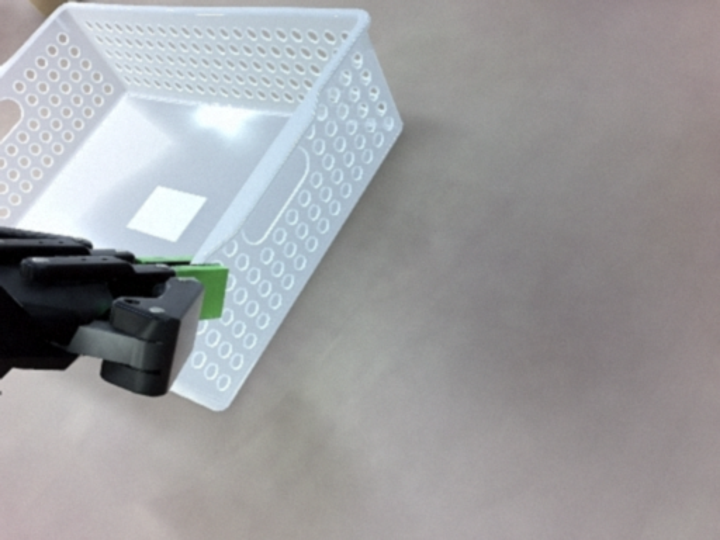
depth of the spot at (560, 421) (inches): 13
depth of the white plastic basket at (262, 165) (inches): 15
depth of the spot at (352, 288) (inches): 17
depth of the spot at (440, 59) (inches): 20
depth of the spot at (101, 468) (inches): 17
depth of the spot at (611, 38) (inches): 18
depth reading for the spot at (433, 390) (inches): 14
camera-to-spot at (416, 145) distance (inches): 18
